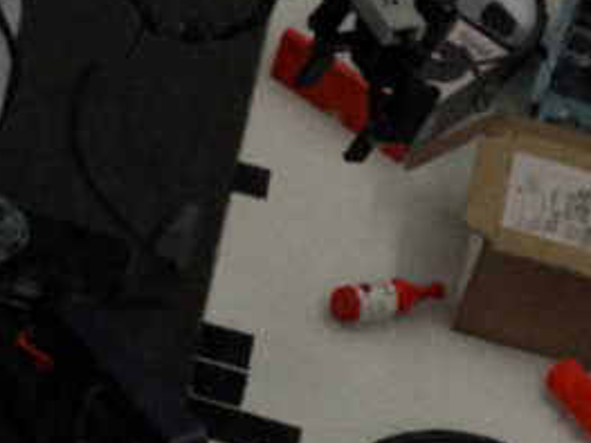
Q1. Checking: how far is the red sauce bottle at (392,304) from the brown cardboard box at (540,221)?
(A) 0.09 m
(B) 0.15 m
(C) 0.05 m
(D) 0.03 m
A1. (B) 0.15 m

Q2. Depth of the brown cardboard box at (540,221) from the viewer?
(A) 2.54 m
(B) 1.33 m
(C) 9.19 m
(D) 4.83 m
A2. (D) 4.83 m

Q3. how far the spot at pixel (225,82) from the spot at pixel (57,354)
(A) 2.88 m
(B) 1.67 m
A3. (B) 1.67 m

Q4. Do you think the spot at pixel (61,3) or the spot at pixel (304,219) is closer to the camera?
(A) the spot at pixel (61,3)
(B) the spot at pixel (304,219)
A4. (B) the spot at pixel (304,219)

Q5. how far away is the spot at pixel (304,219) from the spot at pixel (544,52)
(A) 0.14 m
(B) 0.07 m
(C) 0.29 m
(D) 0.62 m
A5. (D) 0.62 m

